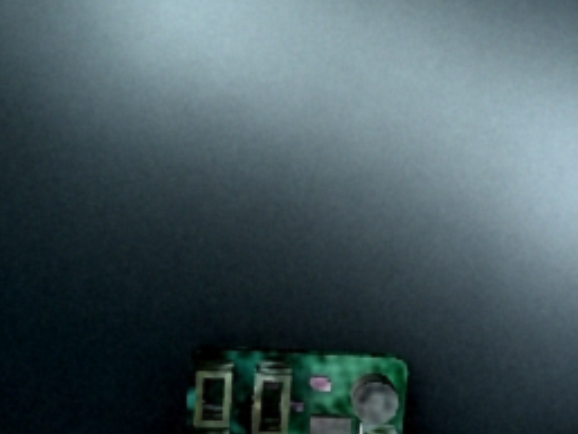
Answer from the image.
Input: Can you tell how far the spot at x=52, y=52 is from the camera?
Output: Around 11.3 centimeters.
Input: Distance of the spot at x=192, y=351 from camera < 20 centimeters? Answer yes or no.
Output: Yes.
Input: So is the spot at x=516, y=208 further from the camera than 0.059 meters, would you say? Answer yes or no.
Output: Yes.
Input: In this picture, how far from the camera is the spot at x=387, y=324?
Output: Close to 12.0 centimeters.
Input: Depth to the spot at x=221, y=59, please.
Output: About 11.4 centimeters.
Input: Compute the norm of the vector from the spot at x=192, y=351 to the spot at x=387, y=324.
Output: approx 2.1 centimeters
